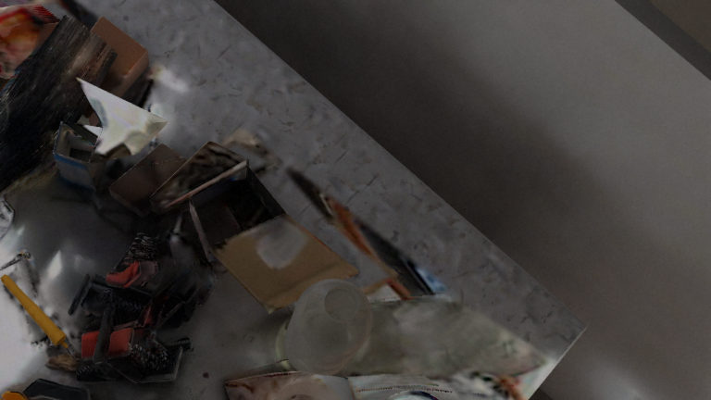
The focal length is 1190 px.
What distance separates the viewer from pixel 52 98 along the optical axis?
108.8 centimetres

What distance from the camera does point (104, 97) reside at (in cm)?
106.7

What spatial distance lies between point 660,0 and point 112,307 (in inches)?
21.81

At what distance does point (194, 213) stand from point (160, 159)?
0.234 feet

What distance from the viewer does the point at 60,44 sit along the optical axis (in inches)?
43.39

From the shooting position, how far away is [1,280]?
3.650 feet

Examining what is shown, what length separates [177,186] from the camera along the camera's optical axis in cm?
112.3

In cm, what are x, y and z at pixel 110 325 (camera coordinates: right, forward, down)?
(-22.5, 109.8, 11.5)

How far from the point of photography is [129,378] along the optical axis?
1.097 metres

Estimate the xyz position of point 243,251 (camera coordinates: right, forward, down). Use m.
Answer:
(-0.102, 1.097, 0.047)

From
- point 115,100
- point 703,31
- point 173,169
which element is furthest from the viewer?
point 173,169

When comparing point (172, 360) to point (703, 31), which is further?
point (172, 360)

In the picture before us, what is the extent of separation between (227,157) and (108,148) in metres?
0.117

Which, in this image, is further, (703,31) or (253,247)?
(253,247)

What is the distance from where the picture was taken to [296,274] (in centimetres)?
110.3

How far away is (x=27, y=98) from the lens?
42.67 inches

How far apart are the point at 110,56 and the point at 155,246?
0.183 m
